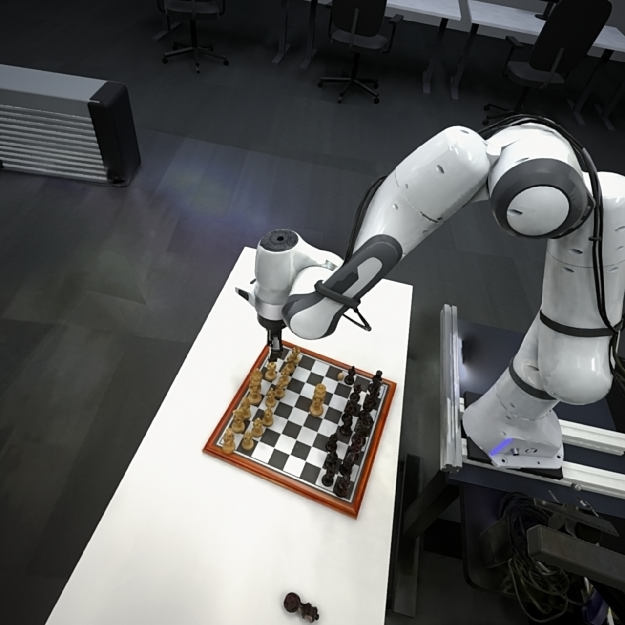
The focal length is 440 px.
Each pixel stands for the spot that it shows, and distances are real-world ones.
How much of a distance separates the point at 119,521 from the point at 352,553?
0.48 m

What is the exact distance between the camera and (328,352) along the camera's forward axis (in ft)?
4.04

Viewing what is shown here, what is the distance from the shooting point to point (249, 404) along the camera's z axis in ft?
3.32

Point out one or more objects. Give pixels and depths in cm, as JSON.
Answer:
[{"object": "power brick", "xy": [500, 537], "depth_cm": 85.1}]

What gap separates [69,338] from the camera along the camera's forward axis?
2.03 m

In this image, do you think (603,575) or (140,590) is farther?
(140,590)

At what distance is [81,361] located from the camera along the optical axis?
6.420 ft

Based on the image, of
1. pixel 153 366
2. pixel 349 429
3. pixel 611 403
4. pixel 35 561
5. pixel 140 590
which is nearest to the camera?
pixel 140 590

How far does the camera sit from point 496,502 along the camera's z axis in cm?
94.6

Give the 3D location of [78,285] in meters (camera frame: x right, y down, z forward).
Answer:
(-1.207, -0.137, 2.250)

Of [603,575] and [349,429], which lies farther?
[349,429]

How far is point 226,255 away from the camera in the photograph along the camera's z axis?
253.6cm

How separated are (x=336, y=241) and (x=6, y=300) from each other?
1.80 meters

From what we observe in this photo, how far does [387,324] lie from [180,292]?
1.35m

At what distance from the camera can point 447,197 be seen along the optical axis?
1.983 feet

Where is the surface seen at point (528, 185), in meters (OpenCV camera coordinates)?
(0.254, -0.149, 0.515)

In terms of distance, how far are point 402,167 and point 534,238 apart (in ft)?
0.68

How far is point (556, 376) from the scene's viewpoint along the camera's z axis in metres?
0.69
